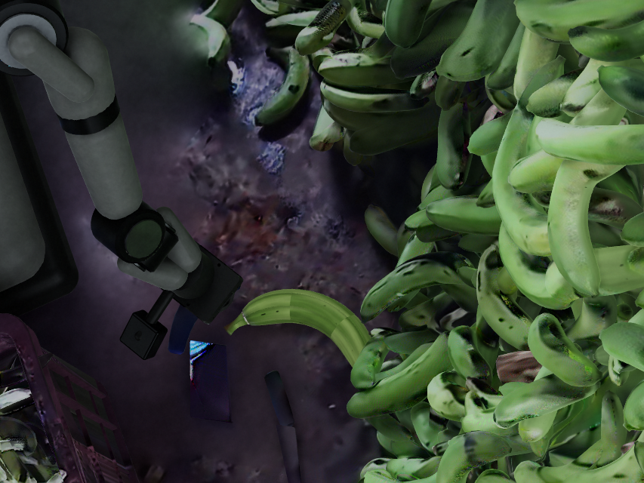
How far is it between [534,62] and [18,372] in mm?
674

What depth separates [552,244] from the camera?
1.920 m

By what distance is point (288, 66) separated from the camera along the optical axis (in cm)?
264.2

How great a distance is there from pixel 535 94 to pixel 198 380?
723mm

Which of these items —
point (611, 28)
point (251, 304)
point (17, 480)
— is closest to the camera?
point (611, 28)

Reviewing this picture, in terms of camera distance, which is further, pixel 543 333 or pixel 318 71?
pixel 318 71

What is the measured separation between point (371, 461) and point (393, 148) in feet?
1.192

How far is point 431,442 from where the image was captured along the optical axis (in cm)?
229.0

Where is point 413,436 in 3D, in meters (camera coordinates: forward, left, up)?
(2.402, -0.103, -0.219)

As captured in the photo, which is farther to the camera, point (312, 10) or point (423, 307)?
point (312, 10)

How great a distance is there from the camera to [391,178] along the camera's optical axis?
2498mm

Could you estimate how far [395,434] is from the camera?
233.9 cm

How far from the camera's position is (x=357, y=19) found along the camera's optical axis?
2.467m

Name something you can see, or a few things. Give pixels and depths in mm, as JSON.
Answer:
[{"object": "flat purple rectangle", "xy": [207, 358], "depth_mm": 2555}, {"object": "blue curved handle", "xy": [183, 327], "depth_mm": 2513}, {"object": "green plantain", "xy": [332, 324], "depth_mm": 2503}]

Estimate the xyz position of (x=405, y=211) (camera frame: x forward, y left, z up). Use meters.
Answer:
(2.488, -0.097, 0.035)

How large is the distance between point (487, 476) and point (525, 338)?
16.7 centimetres

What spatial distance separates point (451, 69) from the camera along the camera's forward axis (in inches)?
82.74

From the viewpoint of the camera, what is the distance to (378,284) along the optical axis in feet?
7.770
